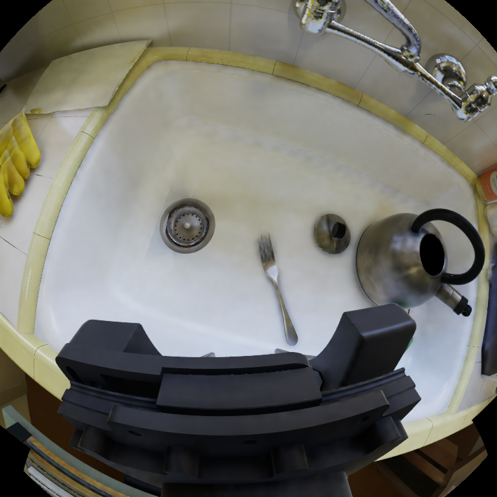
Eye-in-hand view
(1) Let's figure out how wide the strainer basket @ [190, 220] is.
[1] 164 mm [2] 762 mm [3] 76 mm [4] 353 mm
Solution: 3
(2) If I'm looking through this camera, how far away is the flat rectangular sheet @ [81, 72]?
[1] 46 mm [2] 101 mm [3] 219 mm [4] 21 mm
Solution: 3
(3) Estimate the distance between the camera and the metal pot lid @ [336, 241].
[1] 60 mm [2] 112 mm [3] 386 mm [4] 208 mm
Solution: 3
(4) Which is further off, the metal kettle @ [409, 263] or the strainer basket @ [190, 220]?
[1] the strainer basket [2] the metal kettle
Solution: 1
